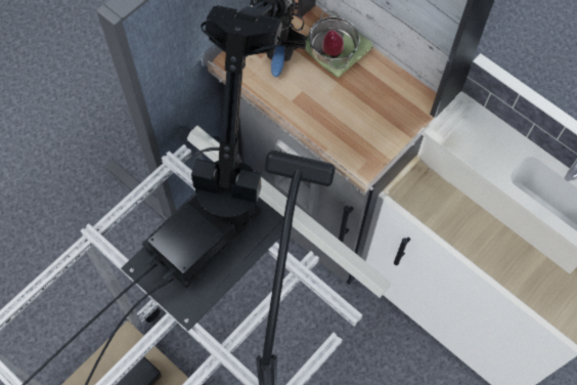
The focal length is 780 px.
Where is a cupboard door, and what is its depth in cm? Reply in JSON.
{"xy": [502, 346], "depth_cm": 162.8}
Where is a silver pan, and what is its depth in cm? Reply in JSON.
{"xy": [322, 24], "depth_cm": 152.3}
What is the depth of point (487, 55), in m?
2.264
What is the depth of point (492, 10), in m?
2.333
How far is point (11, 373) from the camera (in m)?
1.249
